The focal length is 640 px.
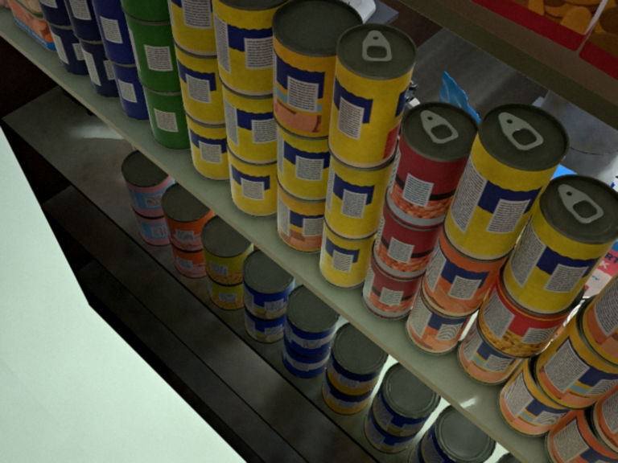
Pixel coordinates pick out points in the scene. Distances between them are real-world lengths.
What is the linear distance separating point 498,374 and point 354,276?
6.24 inches

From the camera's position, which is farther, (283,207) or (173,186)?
(173,186)

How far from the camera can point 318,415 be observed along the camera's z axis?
1.159 metres

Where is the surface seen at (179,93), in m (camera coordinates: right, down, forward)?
(-0.134, -0.143, 0.657)

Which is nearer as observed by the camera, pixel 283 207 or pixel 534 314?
pixel 534 314

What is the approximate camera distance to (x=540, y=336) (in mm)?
477

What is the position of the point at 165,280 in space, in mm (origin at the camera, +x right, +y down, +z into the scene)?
(-291, 99, 1291)

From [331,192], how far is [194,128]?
0.646 ft

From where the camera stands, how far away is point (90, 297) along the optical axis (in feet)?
5.724

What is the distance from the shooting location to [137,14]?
22.59 inches

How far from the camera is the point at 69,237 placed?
1.515 m

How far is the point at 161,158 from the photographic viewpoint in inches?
28.41

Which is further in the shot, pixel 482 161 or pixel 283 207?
pixel 283 207

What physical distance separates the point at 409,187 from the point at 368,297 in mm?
188

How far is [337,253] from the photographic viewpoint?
0.588 m

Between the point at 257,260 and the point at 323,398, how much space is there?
220 millimetres

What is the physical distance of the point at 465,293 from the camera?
1.597 ft

